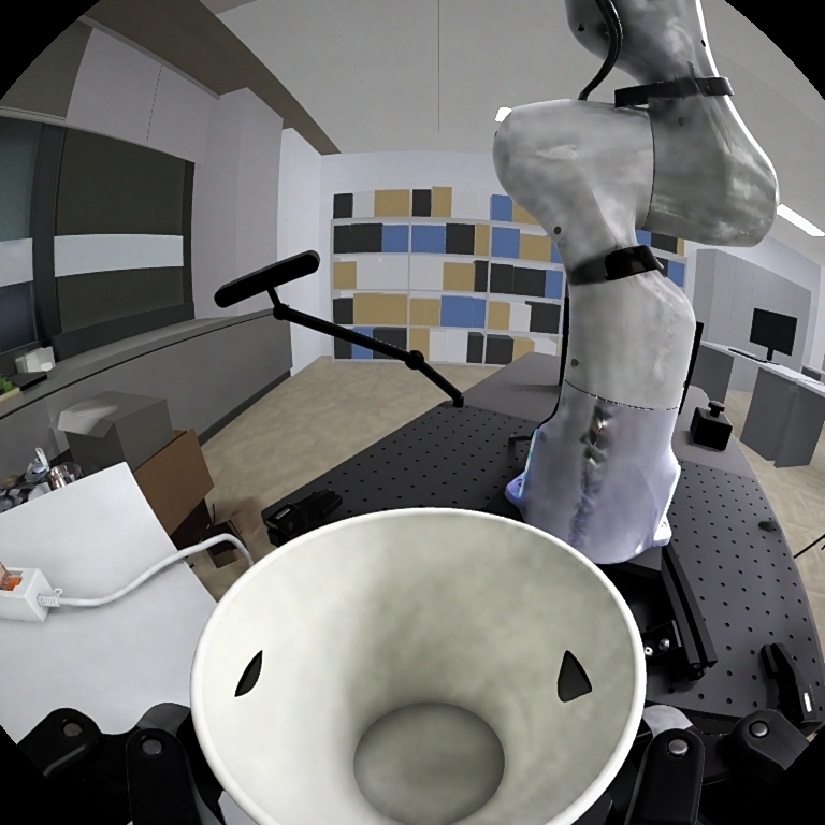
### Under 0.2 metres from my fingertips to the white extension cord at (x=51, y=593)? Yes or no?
No

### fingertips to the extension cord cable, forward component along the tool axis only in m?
0.133

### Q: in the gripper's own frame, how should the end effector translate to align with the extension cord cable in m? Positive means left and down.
(+0.337, +0.128)

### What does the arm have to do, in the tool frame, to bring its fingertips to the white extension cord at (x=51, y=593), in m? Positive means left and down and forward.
(+0.406, +0.134, +0.124)

